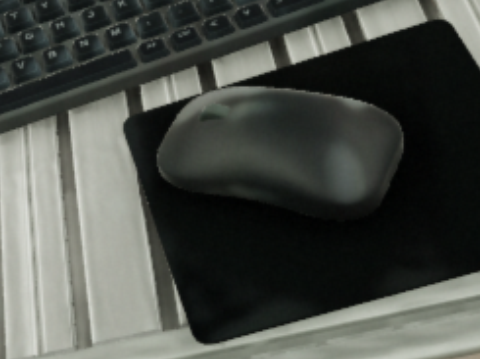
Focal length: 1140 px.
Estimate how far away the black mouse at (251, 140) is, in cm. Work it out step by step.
Physical span: about 11.0 cm
Opposite edges: (172, 123), (395, 171)
Span in pixels = sqrt((395 - 172)^2 + (171 - 123)^2) = 228 px
Depth = focal length * physical span / span in pixels = 1140 * 11.0 / 228 = 55.0 cm
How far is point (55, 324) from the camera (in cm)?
52.0
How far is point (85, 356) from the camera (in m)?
0.50
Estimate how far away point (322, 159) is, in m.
0.50
